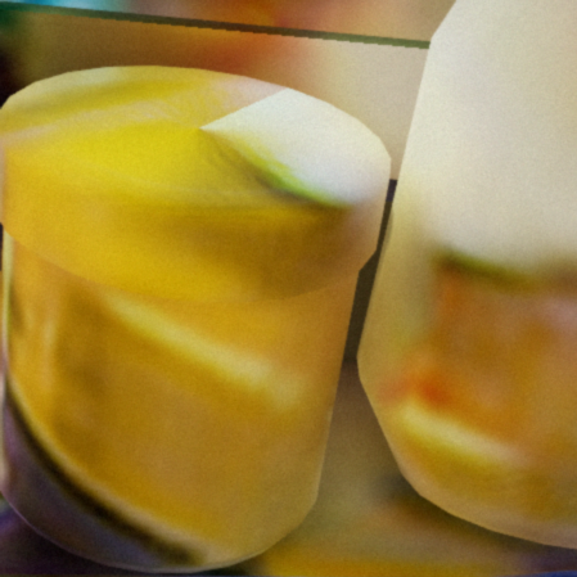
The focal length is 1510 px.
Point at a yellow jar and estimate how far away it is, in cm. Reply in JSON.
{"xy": [171, 392], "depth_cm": 33.1}
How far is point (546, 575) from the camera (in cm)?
37.2
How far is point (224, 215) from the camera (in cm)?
31.3
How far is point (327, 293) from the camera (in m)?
0.339
